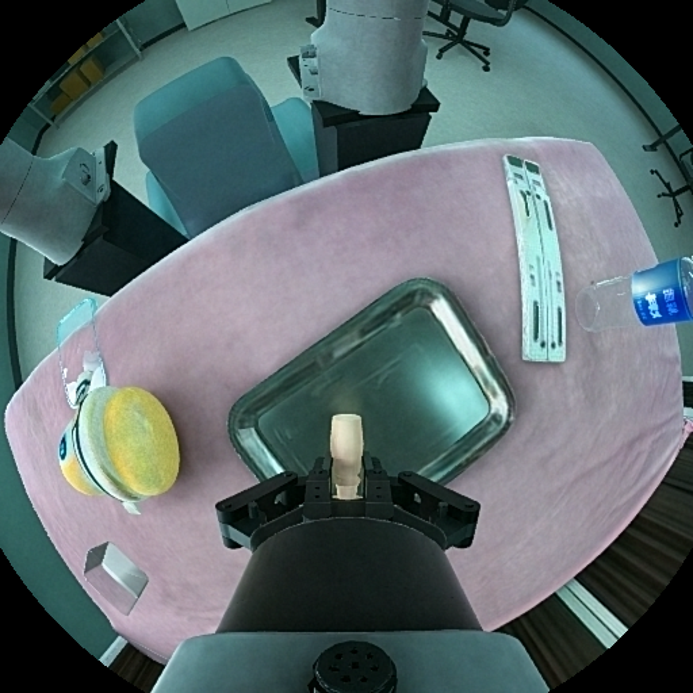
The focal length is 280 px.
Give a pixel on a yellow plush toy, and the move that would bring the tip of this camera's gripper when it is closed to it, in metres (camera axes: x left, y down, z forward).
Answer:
[96, 447], offset (0.221, -0.001, -0.034)

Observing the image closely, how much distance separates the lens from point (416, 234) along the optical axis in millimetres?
268

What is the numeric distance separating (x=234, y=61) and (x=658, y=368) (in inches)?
36.36

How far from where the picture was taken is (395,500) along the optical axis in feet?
0.483

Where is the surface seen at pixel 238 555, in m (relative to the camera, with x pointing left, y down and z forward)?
(0.130, 0.253, 0.249)

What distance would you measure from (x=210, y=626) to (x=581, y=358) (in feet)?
2.236

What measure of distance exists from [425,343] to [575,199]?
1.144ft

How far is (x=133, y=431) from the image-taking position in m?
0.184

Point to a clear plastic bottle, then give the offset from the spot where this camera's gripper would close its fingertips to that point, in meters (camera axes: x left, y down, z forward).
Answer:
(644, 303), offset (-0.289, -0.131, -0.042)

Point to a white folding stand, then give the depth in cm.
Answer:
(543, 271), 25.5 cm

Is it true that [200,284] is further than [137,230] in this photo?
No

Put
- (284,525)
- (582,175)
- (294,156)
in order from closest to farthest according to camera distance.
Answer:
(284,525) → (582,175) → (294,156)

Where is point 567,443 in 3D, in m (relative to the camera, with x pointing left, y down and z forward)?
(-0.283, 0.124, 0.258)

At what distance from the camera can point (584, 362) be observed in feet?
0.863

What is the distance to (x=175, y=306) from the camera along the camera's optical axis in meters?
0.261

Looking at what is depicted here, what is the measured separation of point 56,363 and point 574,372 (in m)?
0.732

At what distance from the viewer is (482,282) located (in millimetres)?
266

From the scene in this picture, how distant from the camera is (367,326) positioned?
24.9cm

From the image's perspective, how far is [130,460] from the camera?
174 mm

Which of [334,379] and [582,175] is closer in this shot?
[334,379]
